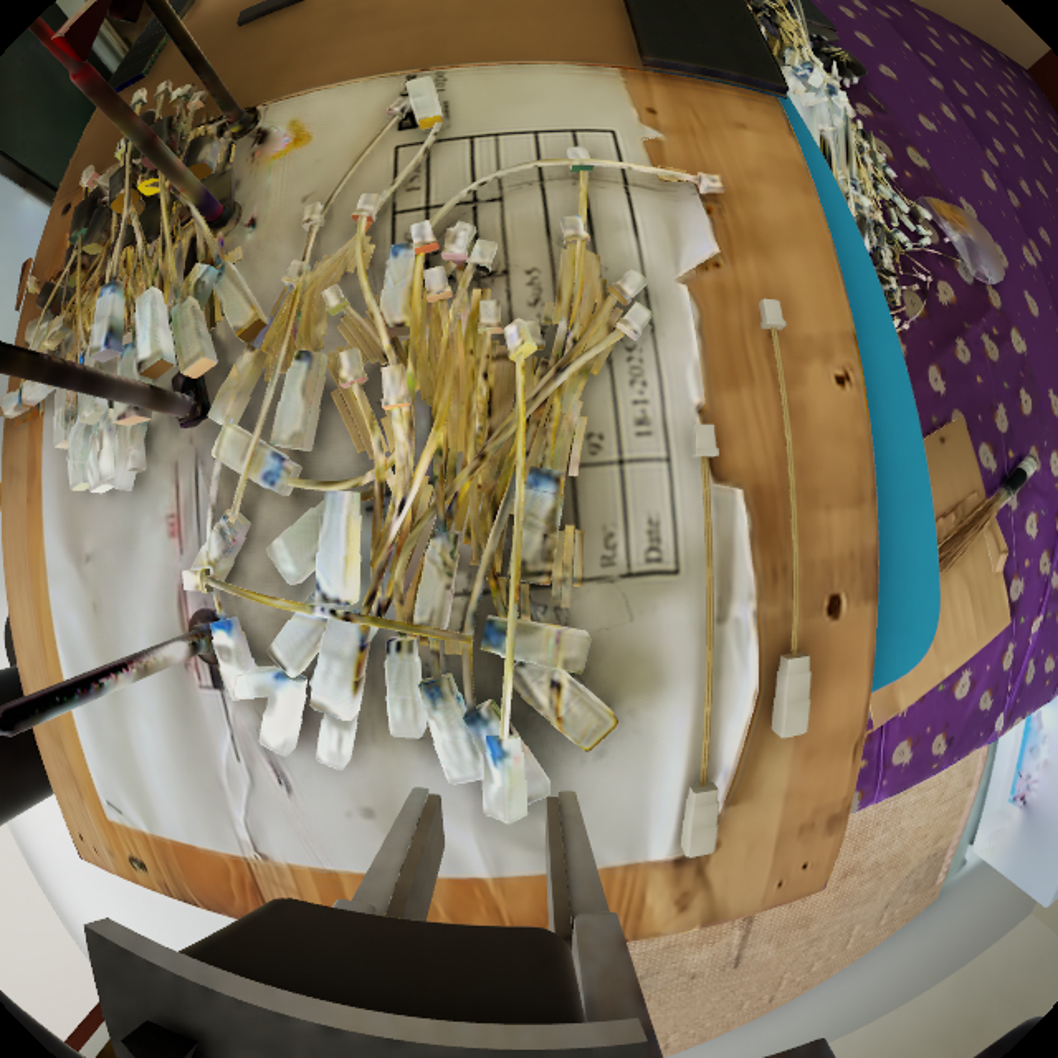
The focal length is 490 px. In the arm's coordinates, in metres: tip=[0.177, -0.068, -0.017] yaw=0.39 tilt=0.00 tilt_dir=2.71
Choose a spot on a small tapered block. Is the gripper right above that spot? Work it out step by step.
Small tapered block: pixel (797, 703)
Where the gripper would land: (498, 782)
Gap right in the picture: about 0.098 m
Gap up in the picture: about 0.016 m
Picture right, in the arm's axes = (cos(yaw), sin(yaw)) = (cos(0.39), sin(0.39)) = (0.925, 0.380)
Picture up, in the arm's axes = (-sin(yaw), cos(yaw)) = (-0.380, 0.925)
Move = gap right * picture right + gap up * picture up = 0.098 * (0.925, 0.380) + 0.016 * (-0.380, 0.925) = (0.085, 0.052) m
New position = tip + move = (0.177, -0.068) + (0.085, 0.052) = (0.262, -0.016) m
Distance to move = sqrt(0.085^2 + 0.052^2) = 0.100 m
Lined up (within 0.02 m)? 0.100 >= 0.02, so no
